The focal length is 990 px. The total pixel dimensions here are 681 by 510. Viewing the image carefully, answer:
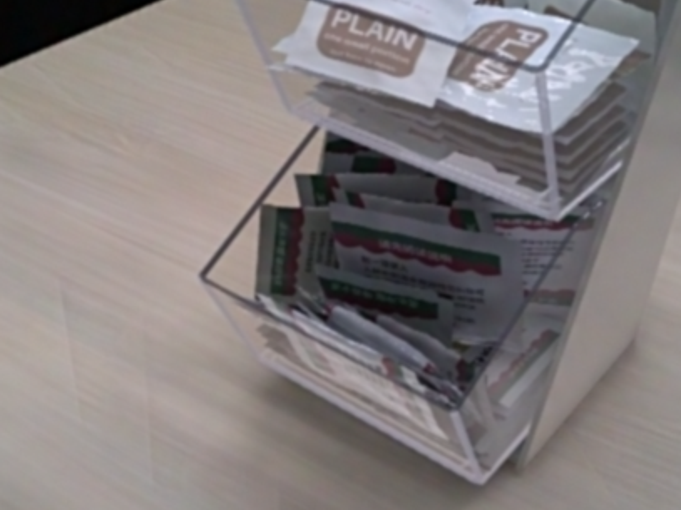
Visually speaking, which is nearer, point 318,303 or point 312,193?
point 318,303

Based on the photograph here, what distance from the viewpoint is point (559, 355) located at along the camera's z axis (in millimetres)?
411

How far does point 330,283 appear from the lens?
0.391m

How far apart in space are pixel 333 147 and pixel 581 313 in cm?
12.9

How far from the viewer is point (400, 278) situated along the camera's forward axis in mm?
395

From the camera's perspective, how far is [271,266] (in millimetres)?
429

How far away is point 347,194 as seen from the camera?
0.418 m

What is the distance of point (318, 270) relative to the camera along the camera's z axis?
38.7 centimetres

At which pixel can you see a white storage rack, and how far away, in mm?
[621, 268], 433 mm

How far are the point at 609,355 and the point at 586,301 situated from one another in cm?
8.7

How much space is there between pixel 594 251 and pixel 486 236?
48mm

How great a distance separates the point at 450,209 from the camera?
1.352 feet

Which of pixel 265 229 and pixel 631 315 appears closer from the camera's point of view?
pixel 265 229

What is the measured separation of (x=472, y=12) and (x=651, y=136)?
83 millimetres

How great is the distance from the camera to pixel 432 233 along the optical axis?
14.98 inches

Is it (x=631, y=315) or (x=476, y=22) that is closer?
(x=476, y=22)

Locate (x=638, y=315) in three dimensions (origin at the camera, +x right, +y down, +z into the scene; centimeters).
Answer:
(14.8, 3.0, 50.0)

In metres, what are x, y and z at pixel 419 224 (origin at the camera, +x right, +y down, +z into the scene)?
(0.030, -0.011, 0.381)
